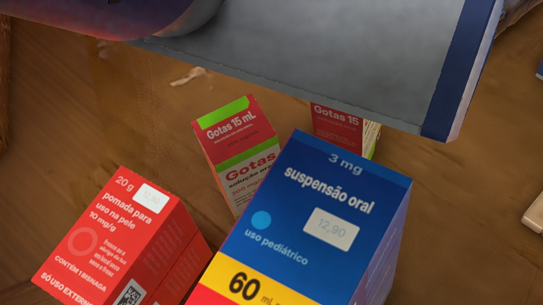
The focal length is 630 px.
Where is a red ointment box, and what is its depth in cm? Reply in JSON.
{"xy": [97, 257], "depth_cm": 32.8}
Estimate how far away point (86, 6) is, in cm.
10.8
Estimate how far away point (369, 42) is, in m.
0.142
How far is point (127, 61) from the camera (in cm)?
49.7
